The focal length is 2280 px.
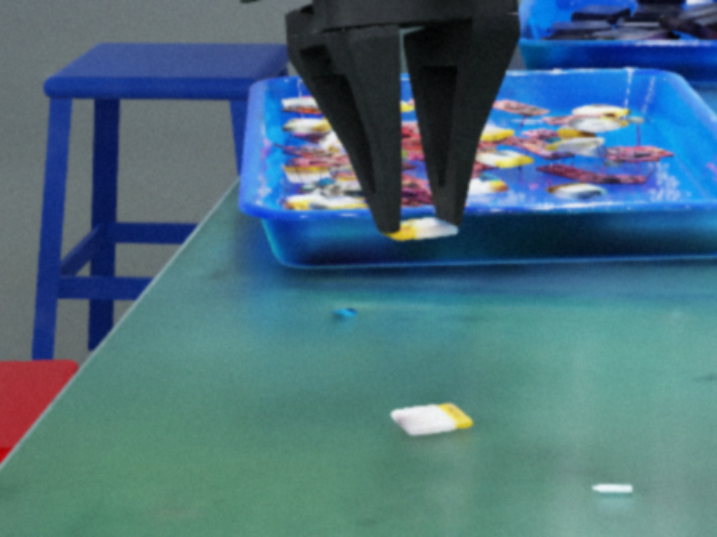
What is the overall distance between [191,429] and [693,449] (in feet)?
0.585

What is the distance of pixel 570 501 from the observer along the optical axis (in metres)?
0.741

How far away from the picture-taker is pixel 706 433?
800 millimetres

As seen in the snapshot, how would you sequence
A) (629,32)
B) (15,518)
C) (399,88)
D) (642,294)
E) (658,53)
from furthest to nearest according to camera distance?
(629,32) → (658,53) → (642,294) → (399,88) → (15,518)

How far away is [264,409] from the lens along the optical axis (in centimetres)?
83.5

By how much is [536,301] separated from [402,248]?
0.256 ft

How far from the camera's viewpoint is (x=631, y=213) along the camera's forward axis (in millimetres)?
1008

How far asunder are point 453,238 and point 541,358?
0.137m

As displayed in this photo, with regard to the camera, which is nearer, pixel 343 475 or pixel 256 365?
pixel 343 475

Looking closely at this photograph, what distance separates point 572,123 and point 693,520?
1.496 ft

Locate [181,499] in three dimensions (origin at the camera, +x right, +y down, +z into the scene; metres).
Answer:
(-0.058, 0.076, 0.750)

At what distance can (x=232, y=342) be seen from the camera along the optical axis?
0.916 meters

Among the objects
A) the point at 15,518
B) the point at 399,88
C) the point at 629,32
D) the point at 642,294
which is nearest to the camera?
the point at 15,518

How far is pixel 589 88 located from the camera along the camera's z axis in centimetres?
130.9

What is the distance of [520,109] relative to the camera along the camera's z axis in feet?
3.902

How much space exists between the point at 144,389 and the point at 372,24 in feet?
0.569

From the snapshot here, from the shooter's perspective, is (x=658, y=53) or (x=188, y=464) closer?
(x=188, y=464)

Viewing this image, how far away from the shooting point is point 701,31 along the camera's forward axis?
1491mm

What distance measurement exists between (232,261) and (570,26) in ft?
1.962

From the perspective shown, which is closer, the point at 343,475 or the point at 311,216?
the point at 343,475

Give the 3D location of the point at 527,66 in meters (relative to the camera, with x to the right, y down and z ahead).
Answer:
(0.106, -0.128, 1.431)

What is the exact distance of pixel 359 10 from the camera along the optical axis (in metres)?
0.779

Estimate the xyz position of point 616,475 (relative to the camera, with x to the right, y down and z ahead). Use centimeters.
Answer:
(8.7, 6.9, 76.2)
